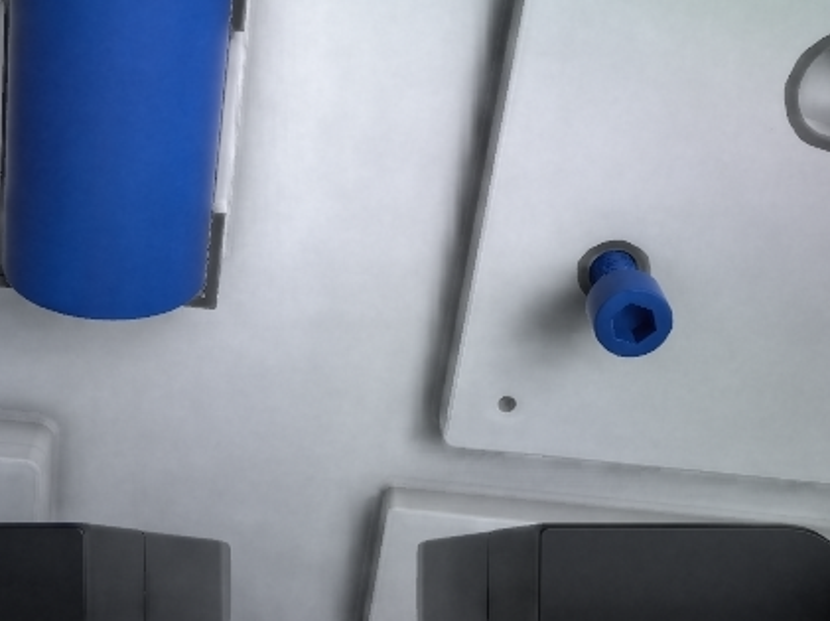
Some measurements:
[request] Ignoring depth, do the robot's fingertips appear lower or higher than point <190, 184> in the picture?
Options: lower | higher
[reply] lower
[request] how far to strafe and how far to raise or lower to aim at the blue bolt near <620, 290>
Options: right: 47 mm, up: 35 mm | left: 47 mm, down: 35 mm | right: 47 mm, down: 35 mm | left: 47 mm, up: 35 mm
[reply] right: 47 mm, up: 35 mm
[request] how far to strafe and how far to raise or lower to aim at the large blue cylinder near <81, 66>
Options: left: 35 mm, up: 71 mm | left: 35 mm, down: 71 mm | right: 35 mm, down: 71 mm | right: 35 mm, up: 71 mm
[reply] left: 35 mm, up: 71 mm
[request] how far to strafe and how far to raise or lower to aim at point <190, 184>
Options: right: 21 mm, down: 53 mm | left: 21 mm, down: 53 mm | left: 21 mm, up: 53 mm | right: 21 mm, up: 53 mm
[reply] left: 21 mm, up: 53 mm
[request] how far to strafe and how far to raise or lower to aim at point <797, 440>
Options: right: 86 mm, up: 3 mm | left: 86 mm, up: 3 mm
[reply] right: 86 mm, up: 3 mm
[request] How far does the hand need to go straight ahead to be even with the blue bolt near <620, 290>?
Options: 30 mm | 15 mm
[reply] 30 mm
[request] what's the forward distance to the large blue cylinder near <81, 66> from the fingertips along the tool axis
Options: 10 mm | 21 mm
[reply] 10 mm
